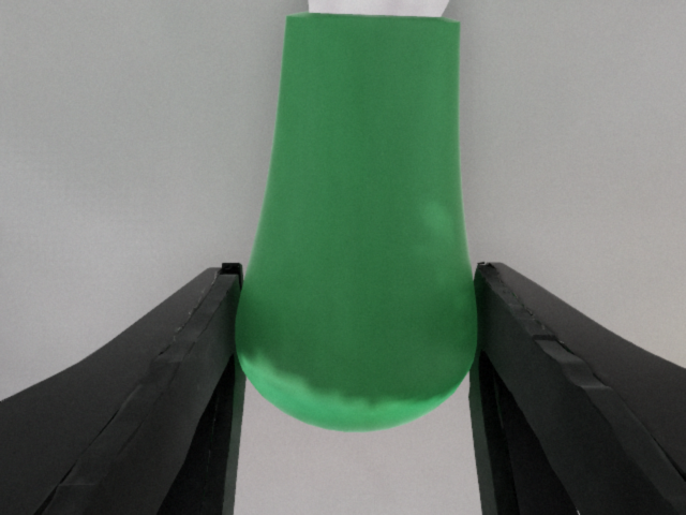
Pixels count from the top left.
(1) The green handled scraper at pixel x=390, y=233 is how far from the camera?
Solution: 8.2 cm
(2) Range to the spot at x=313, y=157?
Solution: 8.1 cm
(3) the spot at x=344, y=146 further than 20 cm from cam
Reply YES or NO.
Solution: NO
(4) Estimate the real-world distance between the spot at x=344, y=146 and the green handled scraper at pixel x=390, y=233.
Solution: 1.2 cm
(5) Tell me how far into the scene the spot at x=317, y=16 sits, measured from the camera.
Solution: 7.7 cm
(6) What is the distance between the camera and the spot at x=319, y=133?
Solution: 8.0 cm
